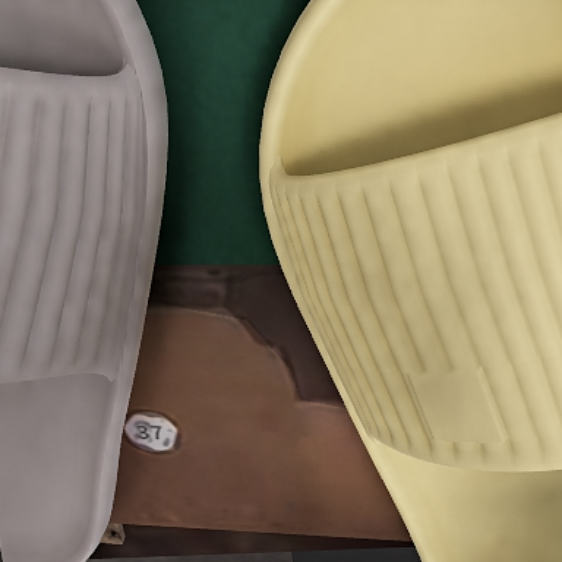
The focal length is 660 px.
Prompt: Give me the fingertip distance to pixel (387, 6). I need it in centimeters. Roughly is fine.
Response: 13

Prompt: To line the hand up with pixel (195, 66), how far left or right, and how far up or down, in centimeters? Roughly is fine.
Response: left by 4 and up by 7

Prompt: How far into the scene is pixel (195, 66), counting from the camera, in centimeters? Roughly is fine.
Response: 19

